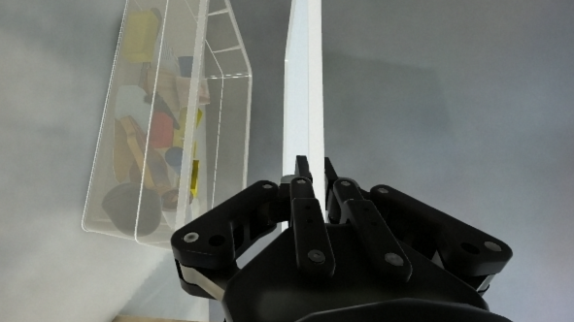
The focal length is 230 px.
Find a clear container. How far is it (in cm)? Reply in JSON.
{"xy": [163, 111], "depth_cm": 22.6}
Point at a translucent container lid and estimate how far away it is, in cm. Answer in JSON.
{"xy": [310, 11], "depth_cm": 17.0}
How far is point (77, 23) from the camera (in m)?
0.219
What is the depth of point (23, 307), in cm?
18.0
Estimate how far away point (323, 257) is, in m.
0.075
